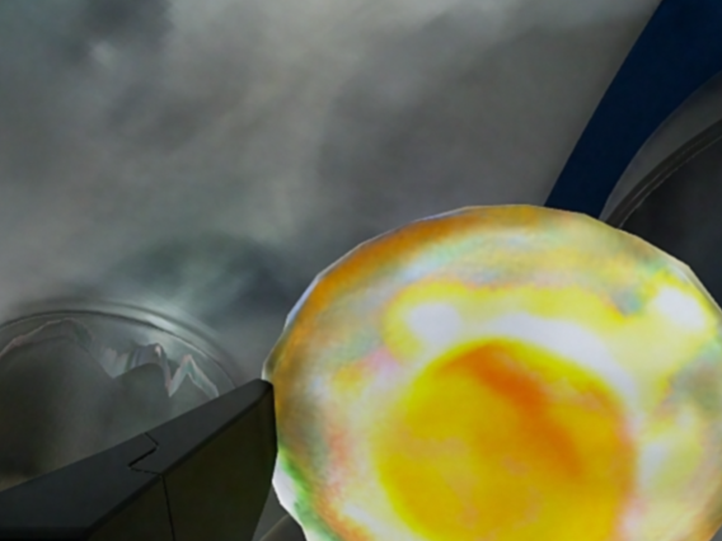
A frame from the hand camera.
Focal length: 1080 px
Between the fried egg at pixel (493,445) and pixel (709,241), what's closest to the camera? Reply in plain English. Of the fried egg at pixel (493,445) and pixel (709,241), the shallower in depth is the fried egg at pixel (493,445).
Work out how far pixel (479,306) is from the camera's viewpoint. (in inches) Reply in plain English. In camera coordinates, pixel (479,306) has a depth of 6.7 in.
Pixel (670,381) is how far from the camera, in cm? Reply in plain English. The distance from the camera to pixel (670,381) is 16.9 cm.
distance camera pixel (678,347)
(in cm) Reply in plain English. Pixel (678,347) appears at a camera distance of 16.7 cm.
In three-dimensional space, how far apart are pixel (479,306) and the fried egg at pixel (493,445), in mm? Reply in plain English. The segment joining pixel (479,306) and the fried egg at pixel (493,445) has a length of 25 mm.
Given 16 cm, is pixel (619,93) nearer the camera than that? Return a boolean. False
